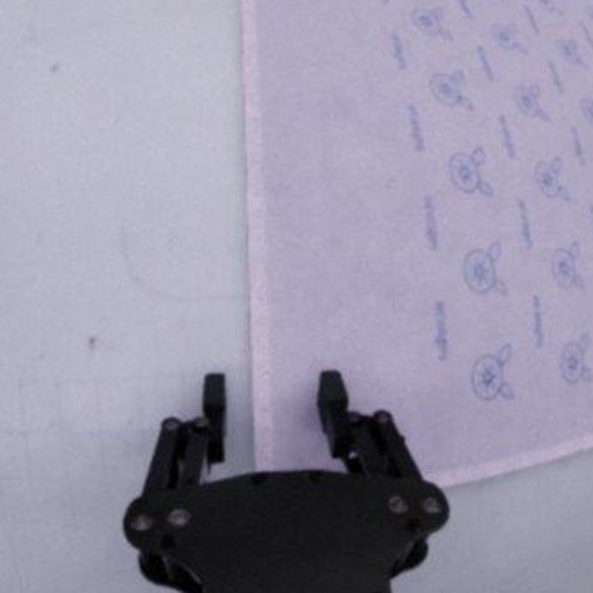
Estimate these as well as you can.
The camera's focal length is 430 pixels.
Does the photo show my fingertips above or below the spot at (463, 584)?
above

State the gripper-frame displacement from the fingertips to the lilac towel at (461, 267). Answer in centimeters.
9.5 to the right, 3.5 up, 4.2 forward

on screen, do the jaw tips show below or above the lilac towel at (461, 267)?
below

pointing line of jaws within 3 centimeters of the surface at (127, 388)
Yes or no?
no

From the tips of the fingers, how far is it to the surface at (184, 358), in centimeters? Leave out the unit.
4.3

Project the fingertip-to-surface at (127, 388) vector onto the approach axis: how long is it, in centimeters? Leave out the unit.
1.3

